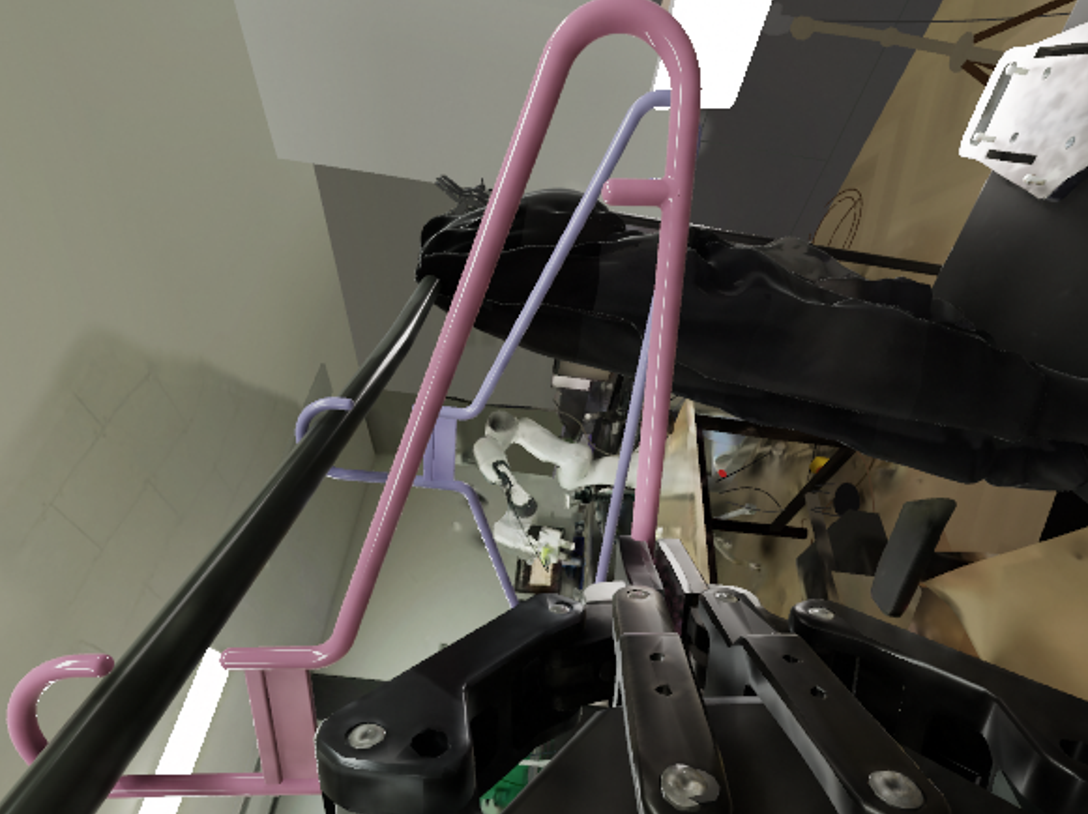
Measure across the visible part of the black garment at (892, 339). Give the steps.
Real size ≈ 23.1 cm
Edge pixels: (860, 452), (910, 279)
Size in pixels = √((910 − 860)² + (452 − 279)²) = 180 px
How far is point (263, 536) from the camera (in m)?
0.26
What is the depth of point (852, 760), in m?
0.07
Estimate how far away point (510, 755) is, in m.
0.11
